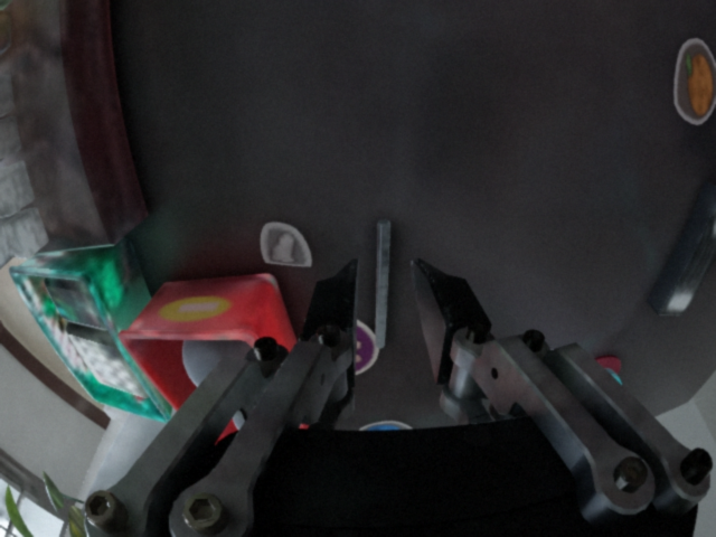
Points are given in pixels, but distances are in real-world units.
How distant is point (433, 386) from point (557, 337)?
108 millimetres

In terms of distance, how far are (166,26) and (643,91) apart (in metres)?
0.254

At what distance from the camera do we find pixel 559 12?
93 mm

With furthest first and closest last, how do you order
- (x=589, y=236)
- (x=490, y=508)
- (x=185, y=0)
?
1. (x=589, y=236)
2. (x=185, y=0)
3. (x=490, y=508)

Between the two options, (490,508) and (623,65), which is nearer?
(490,508)

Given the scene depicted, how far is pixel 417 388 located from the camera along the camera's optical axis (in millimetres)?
242

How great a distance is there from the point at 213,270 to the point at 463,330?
0.520ft

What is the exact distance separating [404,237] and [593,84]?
135 mm

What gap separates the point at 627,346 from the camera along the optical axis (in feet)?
0.726

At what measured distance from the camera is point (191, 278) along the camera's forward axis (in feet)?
0.603

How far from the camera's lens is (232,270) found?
0.179 metres

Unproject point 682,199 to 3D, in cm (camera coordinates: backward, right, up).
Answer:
(-13.8, 23.5, 5.0)

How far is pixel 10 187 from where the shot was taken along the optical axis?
0.290ft

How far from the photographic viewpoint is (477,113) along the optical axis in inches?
5.01

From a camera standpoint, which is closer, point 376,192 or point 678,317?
point 376,192

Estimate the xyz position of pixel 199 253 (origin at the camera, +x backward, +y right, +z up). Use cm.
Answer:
(-17.3, -9.5, 0.9)

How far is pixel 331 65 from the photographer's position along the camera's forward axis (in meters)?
0.118
